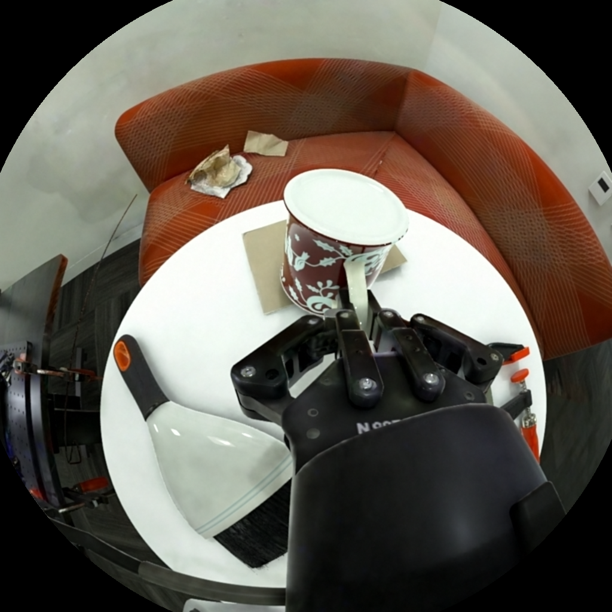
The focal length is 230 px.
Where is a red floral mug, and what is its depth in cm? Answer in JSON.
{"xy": [364, 219], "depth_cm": 14.0}
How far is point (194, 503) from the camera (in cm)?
13.5
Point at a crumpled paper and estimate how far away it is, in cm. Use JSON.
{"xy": [227, 173], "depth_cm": 65.7}
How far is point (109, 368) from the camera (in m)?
0.204
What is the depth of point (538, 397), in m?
0.181
